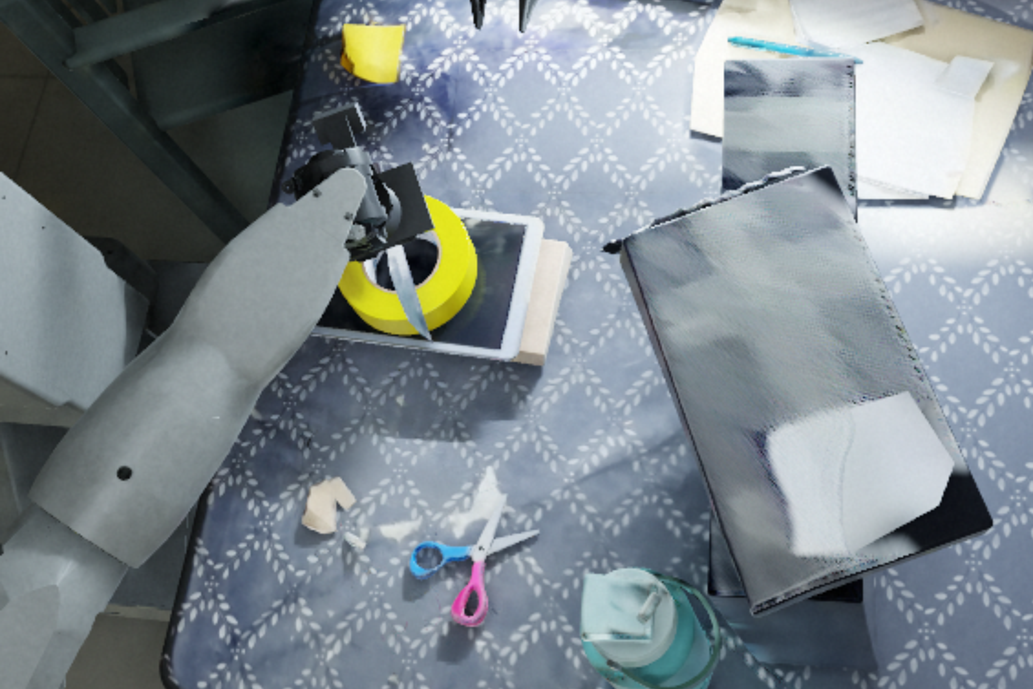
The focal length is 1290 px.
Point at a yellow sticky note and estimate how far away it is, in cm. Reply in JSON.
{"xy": [372, 48], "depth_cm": 148.0}
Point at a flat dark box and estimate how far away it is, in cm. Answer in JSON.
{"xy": [781, 293], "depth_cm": 92.2}
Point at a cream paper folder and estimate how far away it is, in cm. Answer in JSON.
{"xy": [997, 110], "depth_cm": 134.1}
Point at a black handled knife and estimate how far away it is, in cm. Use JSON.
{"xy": [406, 302], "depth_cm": 122.4}
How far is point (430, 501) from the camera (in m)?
1.26
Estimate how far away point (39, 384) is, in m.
1.34
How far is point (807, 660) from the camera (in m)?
1.12
